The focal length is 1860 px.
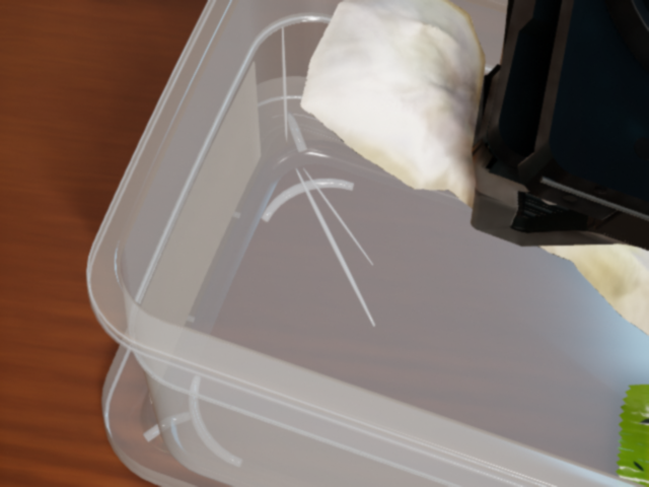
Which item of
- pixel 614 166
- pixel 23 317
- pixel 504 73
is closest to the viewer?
pixel 614 166

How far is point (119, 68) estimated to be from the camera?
0.60m

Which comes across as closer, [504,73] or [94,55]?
[504,73]

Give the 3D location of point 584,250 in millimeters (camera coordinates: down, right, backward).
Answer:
(2, 61, -434)

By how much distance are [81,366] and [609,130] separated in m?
0.25

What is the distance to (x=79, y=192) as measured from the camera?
1.895ft

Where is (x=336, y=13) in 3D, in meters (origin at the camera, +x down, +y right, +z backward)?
(-0.054, 0.003, -0.436)

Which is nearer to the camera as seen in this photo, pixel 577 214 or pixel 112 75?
pixel 577 214

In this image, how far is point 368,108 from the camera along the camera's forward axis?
41.9cm

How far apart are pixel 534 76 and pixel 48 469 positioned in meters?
0.23

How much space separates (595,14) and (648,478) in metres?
0.22

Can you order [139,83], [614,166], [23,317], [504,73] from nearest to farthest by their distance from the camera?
[614,166] < [504,73] < [23,317] < [139,83]

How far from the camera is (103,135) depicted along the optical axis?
58.8 cm

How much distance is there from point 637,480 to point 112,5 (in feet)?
0.76

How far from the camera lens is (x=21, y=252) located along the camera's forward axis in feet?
1.86

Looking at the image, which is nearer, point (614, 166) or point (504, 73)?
point (614, 166)

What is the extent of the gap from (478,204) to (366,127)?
31mm

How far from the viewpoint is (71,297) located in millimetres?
560

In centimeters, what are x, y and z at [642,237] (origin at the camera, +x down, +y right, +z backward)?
(-0.1, 5.9, -34.7)

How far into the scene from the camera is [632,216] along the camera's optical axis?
13.35 inches

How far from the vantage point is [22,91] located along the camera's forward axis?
1.948ft

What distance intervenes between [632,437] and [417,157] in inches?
5.67

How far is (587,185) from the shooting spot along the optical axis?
331mm
